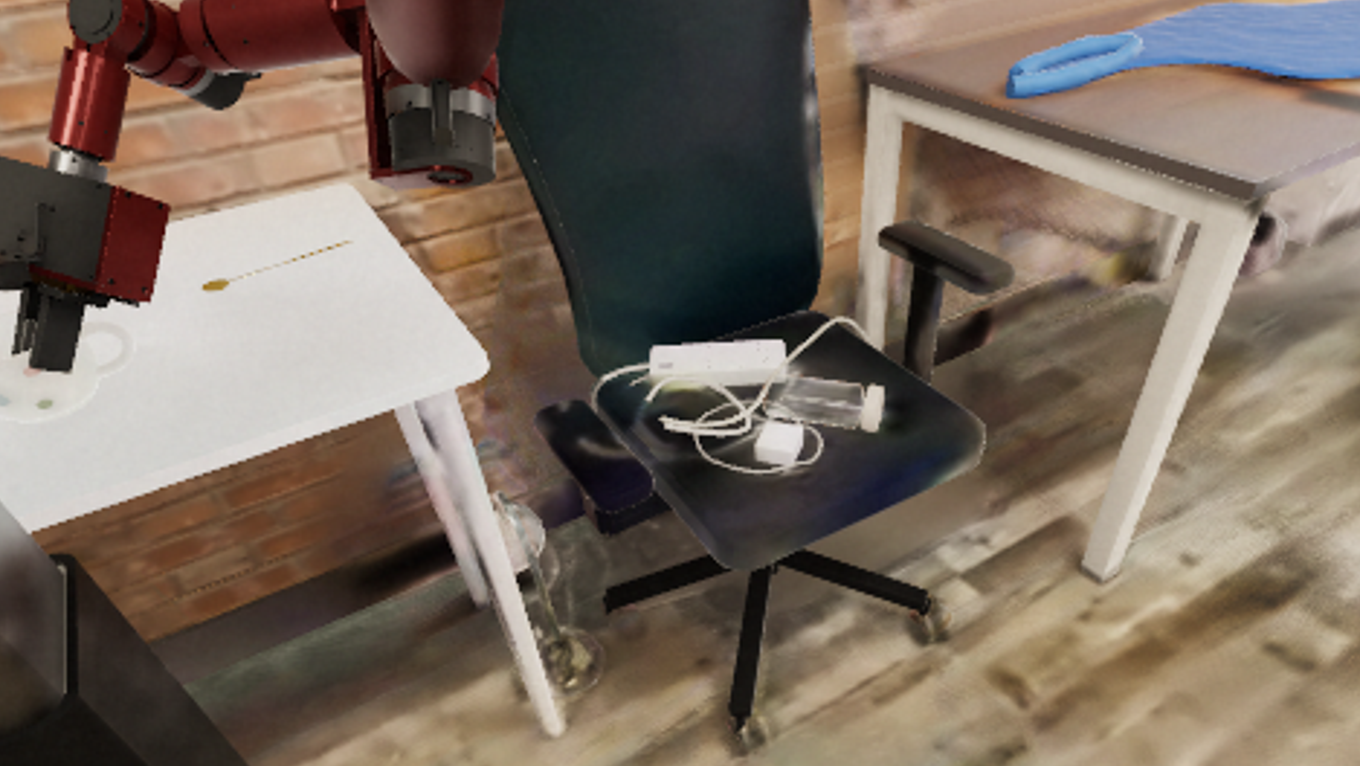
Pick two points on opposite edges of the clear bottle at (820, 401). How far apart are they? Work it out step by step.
Real size ≈ 14.7 cm
Edge pixels: (763, 393), (863, 407)
Size in pixels = sqrt((863 - 763)^2 + (407 - 393)^2) = 101 px
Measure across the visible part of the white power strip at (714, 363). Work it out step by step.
Real size ≈ 21.1 cm
Edge pixels: (649, 365), (782, 361)
Size in pixels = sqrt((782 - 649)^2 + (365 - 361)^2) = 133 px
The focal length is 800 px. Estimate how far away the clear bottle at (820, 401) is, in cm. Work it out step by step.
Depth = focal length * real size / size in pixels = 800 * 14.7 / 101 = 116.4 cm
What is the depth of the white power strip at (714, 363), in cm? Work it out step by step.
Depth = focal length * real size / size in pixels = 800 * 21.1 / 133 = 126.9 cm
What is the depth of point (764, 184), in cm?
130.7
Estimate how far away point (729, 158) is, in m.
1.274
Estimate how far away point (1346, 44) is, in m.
1.430
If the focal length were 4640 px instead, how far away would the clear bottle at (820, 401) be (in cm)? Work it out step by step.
Depth = focal length * real size / size in pixels = 4640 * 14.7 / 101 = 675.3 cm
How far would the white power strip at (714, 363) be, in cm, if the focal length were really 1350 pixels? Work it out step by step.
Depth = focal length * real size / size in pixels = 1350 * 21.1 / 133 = 214.2 cm
